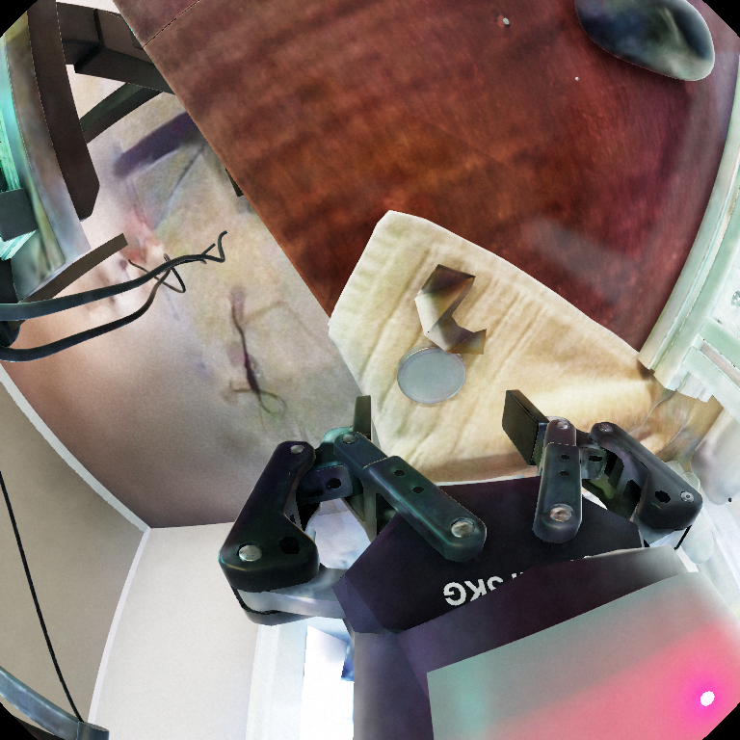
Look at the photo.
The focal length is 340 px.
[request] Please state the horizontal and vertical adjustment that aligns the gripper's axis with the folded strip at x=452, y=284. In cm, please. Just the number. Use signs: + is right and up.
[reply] (0.9, 5.8)
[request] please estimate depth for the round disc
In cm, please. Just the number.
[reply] 20.1
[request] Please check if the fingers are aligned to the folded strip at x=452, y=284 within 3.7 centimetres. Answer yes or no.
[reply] No.
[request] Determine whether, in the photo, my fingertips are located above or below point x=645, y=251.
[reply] Below.
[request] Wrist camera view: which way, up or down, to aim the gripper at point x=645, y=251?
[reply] up
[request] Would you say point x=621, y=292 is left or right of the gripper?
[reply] right
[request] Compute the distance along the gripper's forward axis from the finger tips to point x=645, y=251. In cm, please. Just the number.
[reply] 2.4
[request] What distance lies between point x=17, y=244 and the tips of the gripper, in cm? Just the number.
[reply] 33.5
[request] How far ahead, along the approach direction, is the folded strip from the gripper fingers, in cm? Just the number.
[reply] 2.3
